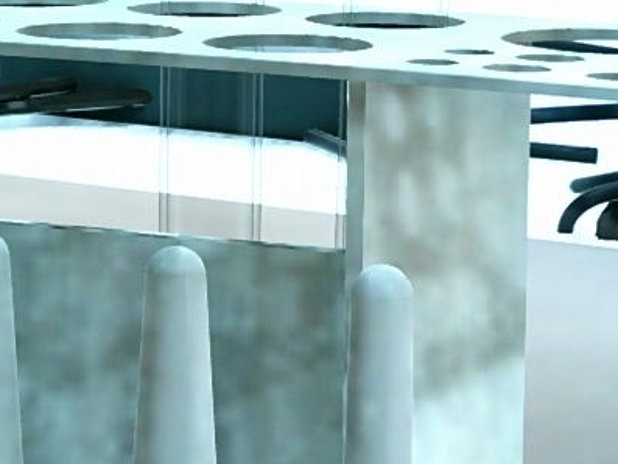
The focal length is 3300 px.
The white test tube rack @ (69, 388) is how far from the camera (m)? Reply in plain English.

That's 0.490m.

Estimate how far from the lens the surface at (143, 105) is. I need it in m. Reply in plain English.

1.101m.

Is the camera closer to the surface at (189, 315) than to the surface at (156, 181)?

yep

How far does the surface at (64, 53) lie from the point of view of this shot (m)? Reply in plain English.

Roughly 0.443m.

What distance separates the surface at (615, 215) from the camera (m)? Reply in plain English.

I'd estimate 0.892m.

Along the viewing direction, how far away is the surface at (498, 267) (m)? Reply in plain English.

0.483m or so.

